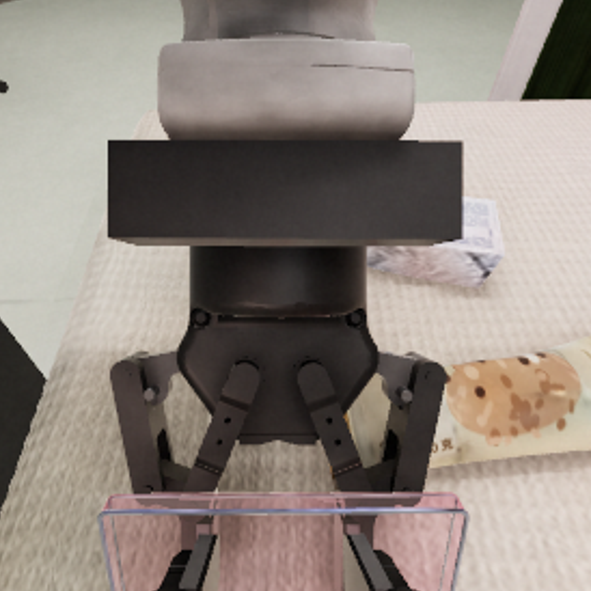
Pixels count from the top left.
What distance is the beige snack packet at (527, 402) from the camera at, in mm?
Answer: 236 millimeters
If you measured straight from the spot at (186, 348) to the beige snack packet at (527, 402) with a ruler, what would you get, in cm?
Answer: 17.5 centimeters
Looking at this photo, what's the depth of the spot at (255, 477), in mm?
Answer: 234 millimeters
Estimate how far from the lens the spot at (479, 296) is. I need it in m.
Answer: 0.321 meters
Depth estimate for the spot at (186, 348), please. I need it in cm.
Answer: 17.5 centimeters
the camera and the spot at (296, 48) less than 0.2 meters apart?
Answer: yes
